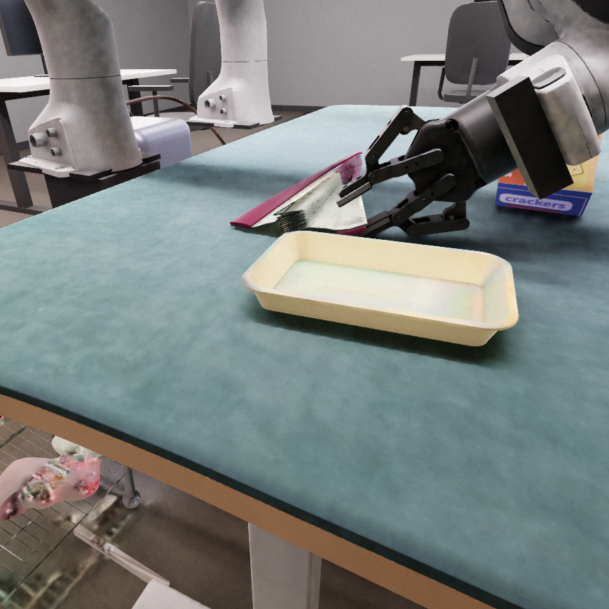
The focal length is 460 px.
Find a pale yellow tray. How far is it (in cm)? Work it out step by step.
Pixel: (447, 305)
Edge pixels: (256, 260), (517, 306)
Size in the image = √((517 - 256)² + (306 - 260)²) = 265 px
Actual size ≈ 19.1 cm
Depth = focal length · actual size / size in the image = 460 · 19.1 / 265 = 33.2 cm
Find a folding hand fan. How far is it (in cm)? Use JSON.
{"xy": [306, 208], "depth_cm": 47.9}
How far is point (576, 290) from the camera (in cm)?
37.1
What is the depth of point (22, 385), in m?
0.29
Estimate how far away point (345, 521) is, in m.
0.20
